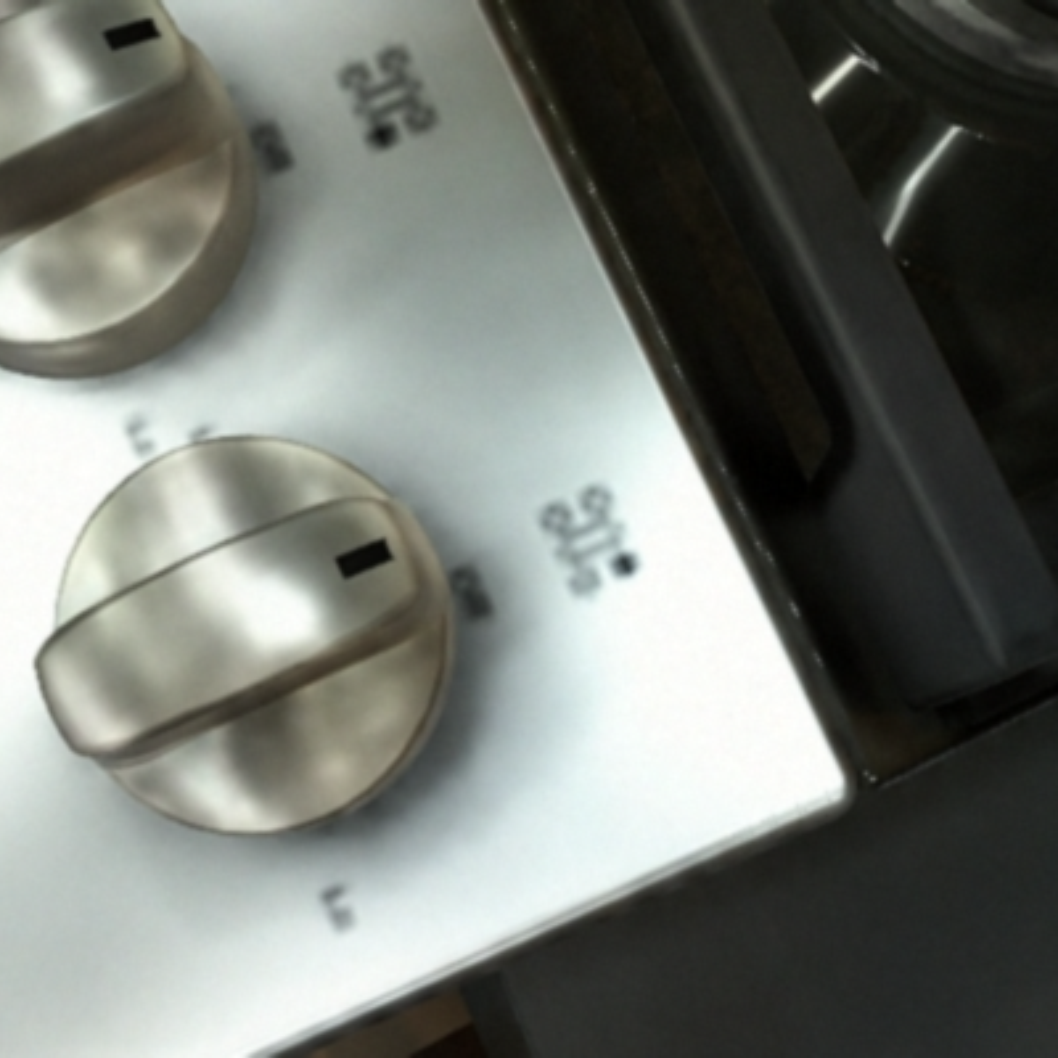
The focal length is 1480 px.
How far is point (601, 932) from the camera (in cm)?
26.6
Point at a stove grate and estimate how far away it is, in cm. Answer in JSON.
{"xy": [929, 535], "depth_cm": 18.2}
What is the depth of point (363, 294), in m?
0.205
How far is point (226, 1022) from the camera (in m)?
0.194
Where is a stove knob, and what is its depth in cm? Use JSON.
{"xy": [324, 675], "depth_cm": 17.8}
